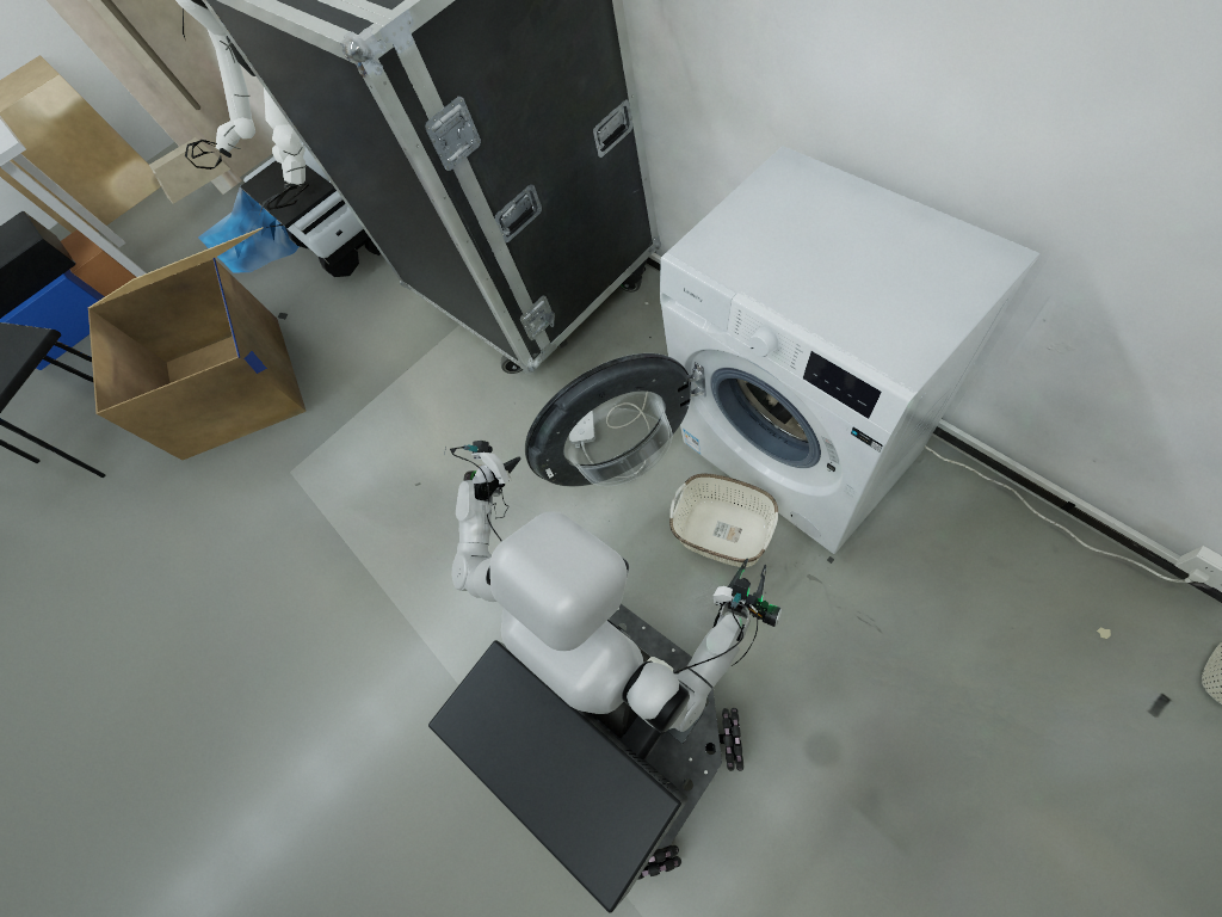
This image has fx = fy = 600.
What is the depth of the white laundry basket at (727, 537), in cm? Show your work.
Physical size ≈ 30.2 cm
Edges: (672, 500), (771, 536)
Size in the image = √((771 − 672)² + (536 − 500)²) = 105 px
Depth = focal length × physical size / size in the image = 600 × 30.2 / 105 = 172.6 cm
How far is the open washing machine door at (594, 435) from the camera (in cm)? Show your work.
Physical size ≈ 47.0 cm
Edges: (536, 475), (688, 373)
Size in the image = √((688 − 536)² + (475 − 373)²) = 183 px
Depth = focal length × physical size / size in the image = 600 × 47.0 / 183 = 154.1 cm
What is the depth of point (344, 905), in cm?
162.4
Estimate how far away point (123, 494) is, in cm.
243.0
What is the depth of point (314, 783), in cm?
178.2
